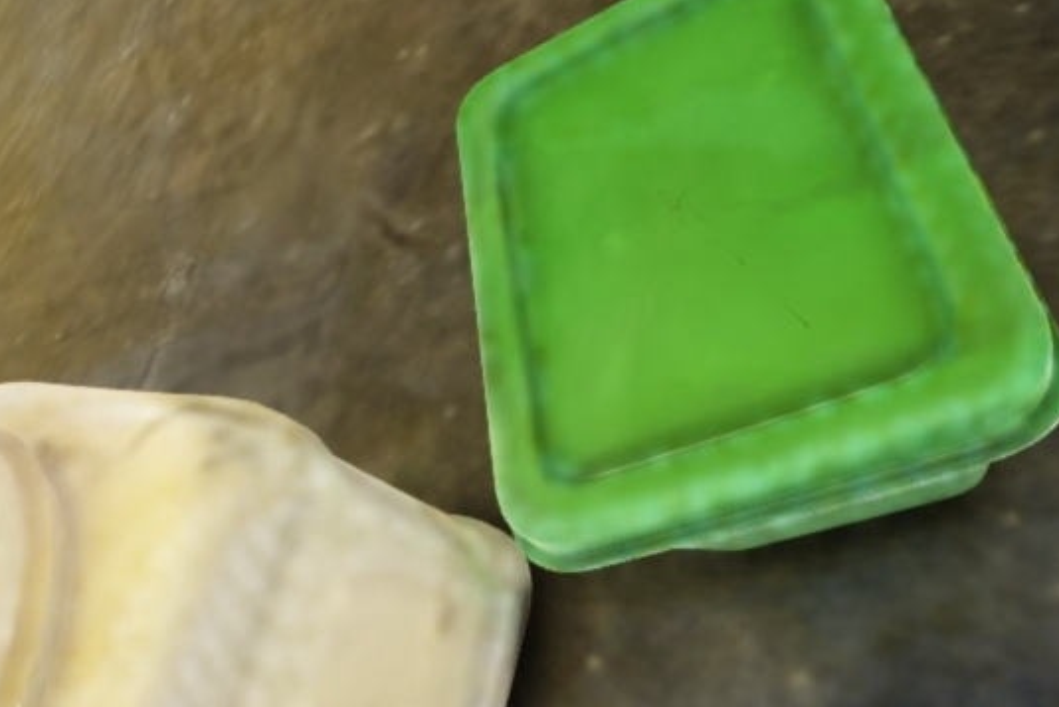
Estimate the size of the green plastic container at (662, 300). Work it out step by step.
Actual span ≈ 8.0 cm
Opposite edges: (486, 397), (963, 149)
Span in pixels = √((963 − 486)² + (397 − 149)²) = 538 px
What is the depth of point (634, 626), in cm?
16.1
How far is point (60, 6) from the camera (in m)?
0.624
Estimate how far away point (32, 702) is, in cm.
8.6
